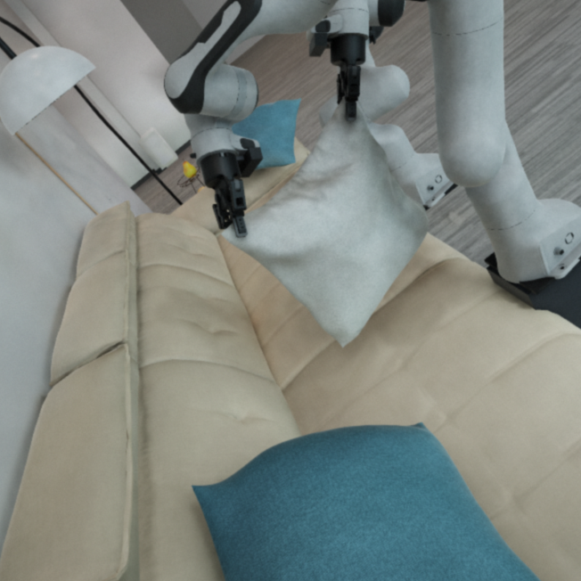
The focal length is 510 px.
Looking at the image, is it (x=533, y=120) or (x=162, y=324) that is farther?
(x=533, y=120)

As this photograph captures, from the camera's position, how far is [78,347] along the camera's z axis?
4.042 feet

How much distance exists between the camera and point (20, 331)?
1.295 m

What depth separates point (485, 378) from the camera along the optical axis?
975 millimetres

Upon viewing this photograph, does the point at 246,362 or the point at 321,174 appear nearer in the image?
the point at 321,174

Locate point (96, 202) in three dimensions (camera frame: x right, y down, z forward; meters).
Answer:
(-1.008, -0.457, 2.658)

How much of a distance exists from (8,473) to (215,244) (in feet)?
4.497

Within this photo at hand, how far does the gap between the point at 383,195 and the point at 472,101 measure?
305 mm

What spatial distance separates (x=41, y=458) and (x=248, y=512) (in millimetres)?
433

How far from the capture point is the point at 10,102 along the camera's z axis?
1.656 m

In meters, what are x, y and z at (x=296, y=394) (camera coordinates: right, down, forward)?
(0.015, 0.264, 1.312)

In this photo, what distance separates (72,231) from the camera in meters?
2.080

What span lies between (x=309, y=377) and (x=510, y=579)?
72.1 centimetres

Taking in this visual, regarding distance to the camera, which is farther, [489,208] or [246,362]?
[246,362]

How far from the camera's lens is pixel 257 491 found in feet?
2.428

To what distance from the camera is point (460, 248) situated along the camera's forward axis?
191.5 centimetres

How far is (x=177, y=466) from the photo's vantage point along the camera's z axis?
92.7 centimetres
